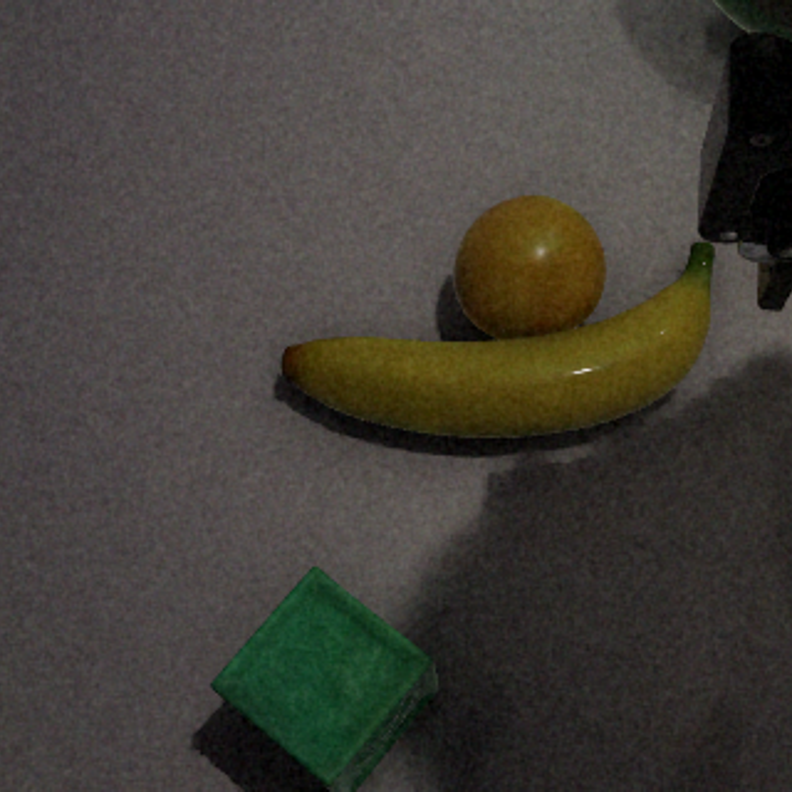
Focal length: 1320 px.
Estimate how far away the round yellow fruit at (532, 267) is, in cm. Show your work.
Real size ≈ 6.1 cm
Edge pixels: (452, 267), (605, 267)
Apparent size = 605 − 452 = 153 px
Depth = focal length × real size ÷ apparent size = 1320 × 6.1 ÷ 153 = 52.6 cm
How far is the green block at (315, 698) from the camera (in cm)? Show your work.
Real size ≈ 5.3 cm
Edge pixels: (276, 744), (383, 620)
Apparent size = √((383 − 276)² + (744 − 620)²) = 164 px
Depth = focal length × real size ÷ apparent size = 1320 × 5.3 ÷ 164 = 42.7 cm
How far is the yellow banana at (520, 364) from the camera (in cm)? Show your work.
Real size ≈ 15.1 cm
Edge pixels: (341, 410), (709, 317)
Apparent size = √((709 − 341)² + (410 − 317)²) = 380 px
Depth = focal length × real size ÷ apparent size = 1320 × 15.1 ÷ 380 = 52.5 cm
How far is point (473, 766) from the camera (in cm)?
48.7
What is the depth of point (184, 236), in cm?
56.8
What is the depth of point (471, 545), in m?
0.519
